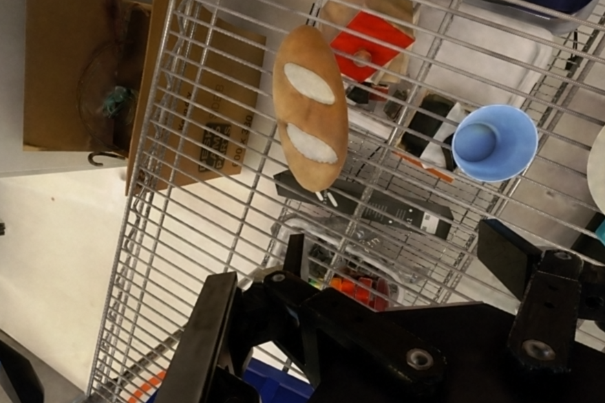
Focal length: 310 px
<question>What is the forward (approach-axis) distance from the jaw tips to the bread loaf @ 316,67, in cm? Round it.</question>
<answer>12 cm</answer>
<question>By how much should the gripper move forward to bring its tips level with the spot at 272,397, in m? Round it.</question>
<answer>0.10 m</answer>
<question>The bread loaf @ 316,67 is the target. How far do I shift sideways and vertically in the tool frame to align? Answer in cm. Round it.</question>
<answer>Left: 4 cm, up: 9 cm</answer>
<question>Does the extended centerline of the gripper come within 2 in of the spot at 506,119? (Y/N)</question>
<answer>N</answer>
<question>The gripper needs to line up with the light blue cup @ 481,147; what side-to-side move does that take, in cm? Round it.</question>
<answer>Right: 10 cm</answer>
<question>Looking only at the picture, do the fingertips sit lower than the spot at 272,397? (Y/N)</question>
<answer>N</answer>
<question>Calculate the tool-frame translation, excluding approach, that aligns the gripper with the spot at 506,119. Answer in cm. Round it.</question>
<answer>Right: 10 cm, up: 6 cm</answer>
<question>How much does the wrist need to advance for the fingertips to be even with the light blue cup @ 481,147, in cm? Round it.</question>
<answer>11 cm</answer>
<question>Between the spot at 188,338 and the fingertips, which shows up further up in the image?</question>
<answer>The fingertips</answer>
